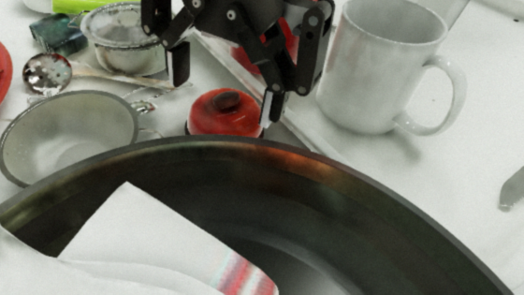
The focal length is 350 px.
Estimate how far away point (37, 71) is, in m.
0.353
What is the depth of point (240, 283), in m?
0.156
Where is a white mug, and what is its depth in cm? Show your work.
Location: (360, 67)
Opposite edges: (380, 133), (419, 3)
Apparent size = sqrt((419 - 380)^2 + (133 - 3)^2) = 136 px
Physical size ≈ 11.7 cm
Distance = focal length * physical size / apparent size = 350 * 11.7 / 136 = 30.1 cm
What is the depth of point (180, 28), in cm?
25.3
